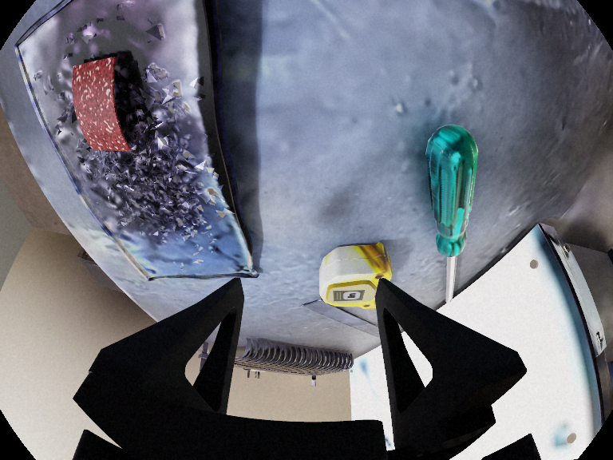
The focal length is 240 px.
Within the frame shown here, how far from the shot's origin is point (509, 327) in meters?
0.151

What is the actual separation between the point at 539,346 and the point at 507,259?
86mm

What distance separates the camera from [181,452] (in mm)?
28

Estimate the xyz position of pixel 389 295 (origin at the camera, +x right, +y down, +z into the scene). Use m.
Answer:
(0.035, 0.027, 0.095)

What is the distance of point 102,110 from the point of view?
6.5 centimetres

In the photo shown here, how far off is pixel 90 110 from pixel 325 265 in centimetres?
16.1

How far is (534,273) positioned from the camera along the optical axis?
0.136 m

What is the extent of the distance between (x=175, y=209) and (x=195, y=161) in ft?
0.121

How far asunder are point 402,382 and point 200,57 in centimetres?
14.4

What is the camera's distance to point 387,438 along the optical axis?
0.285m

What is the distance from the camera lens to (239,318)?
109 mm

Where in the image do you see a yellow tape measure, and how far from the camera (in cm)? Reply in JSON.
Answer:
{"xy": [350, 283], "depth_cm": 15.3}

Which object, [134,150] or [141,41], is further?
[134,150]

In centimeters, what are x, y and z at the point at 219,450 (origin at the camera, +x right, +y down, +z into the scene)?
(-1.6, 4.0, 3.0)

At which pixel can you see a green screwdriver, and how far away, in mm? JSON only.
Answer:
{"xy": [442, 156], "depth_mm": 83}

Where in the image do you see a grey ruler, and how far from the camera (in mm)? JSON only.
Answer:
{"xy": [334, 312], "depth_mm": 257}

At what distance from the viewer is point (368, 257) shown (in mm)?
155

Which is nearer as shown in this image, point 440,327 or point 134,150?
point 440,327

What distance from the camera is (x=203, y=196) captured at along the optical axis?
0.383 feet

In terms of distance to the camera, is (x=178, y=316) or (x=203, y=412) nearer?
(x=203, y=412)
